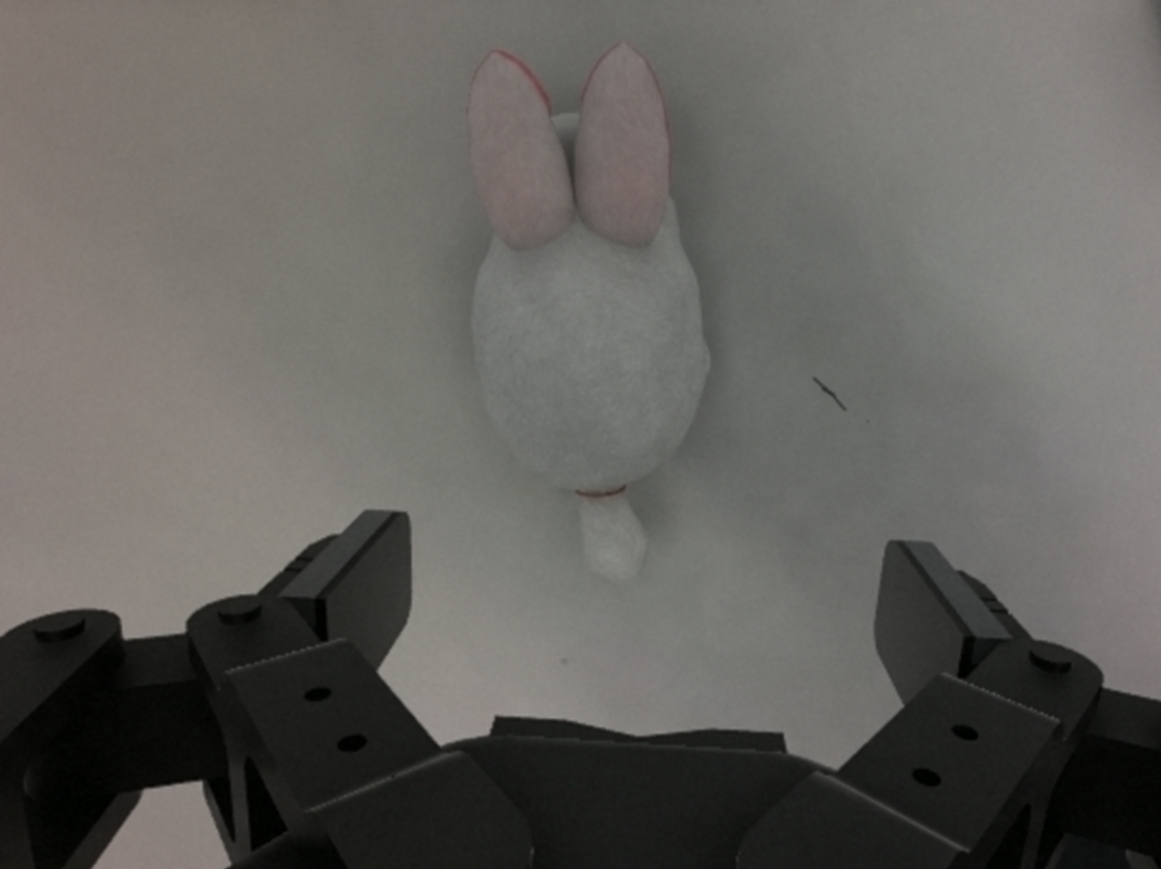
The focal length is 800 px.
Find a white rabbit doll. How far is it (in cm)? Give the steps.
Location: (608, 382)
Opposite edges: (565, 113), (617, 585)
Size in the image = √((617 − 565)² + (585 − 113)²) = 475 px
Actual size ≈ 15.5 cm
Depth = focal length × actual size ÷ size in the image = 800 × 15.5 ÷ 475 = 26.1 cm
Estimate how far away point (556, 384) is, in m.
0.242
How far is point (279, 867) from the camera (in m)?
0.064
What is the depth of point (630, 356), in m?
0.242
